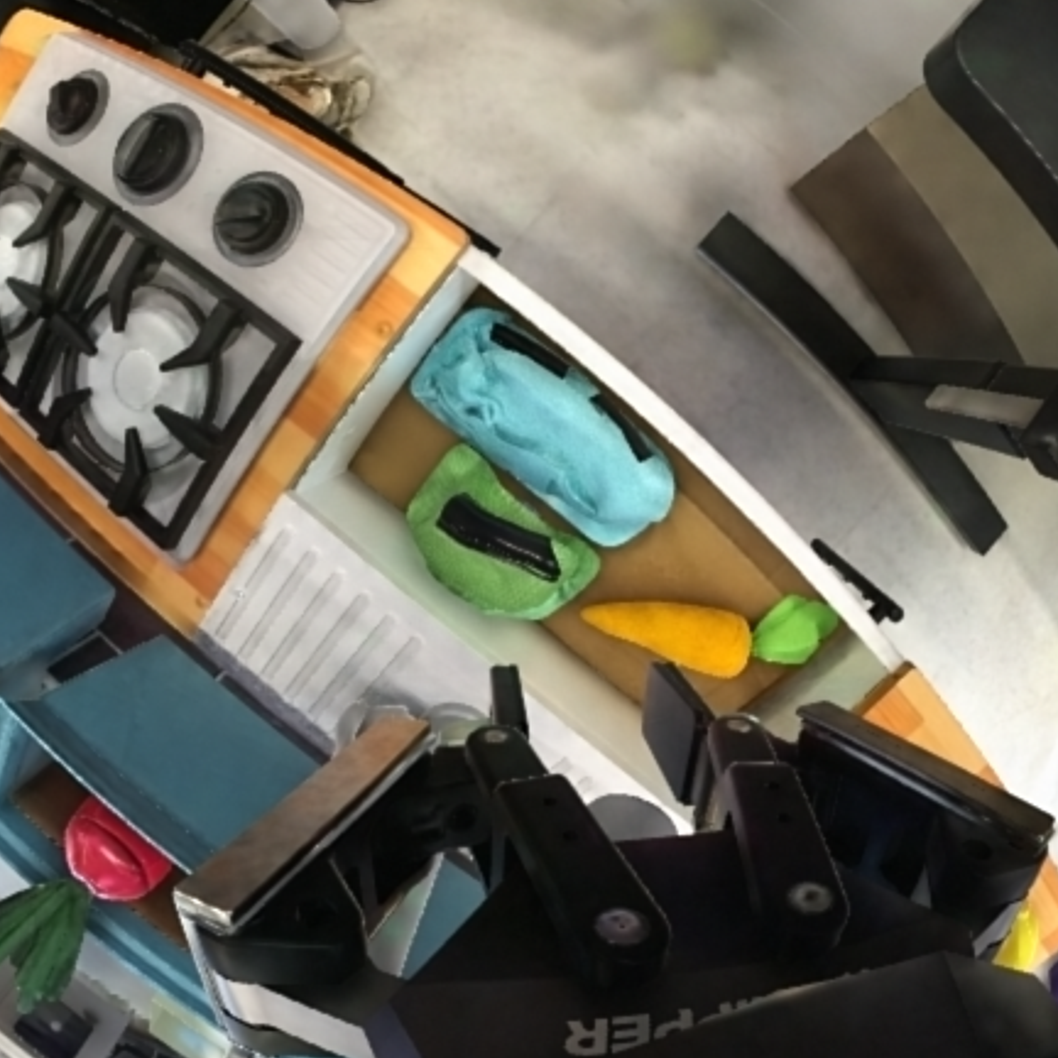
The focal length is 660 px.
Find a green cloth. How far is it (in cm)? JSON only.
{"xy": [473, 554], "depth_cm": 36.5}
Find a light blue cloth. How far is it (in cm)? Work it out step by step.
Location: (508, 397)
Edge pixels: (441, 340), (661, 518)
Span in pixels = sqrt((661 - 441)^2 + (518 - 340)^2) = 283 px
Actual span: about 16.6 cm
Distance = focal length * actual span / span in pixels = 660 * 16.6 / 283 = 38.7 cm
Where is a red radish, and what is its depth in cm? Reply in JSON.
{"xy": [47, 936], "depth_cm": 21.0}
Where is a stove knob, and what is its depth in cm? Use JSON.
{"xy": [148, 140], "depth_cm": 24.8}
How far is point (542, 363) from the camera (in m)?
0.355
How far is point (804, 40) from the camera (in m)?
0.573
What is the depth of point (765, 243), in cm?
67.4
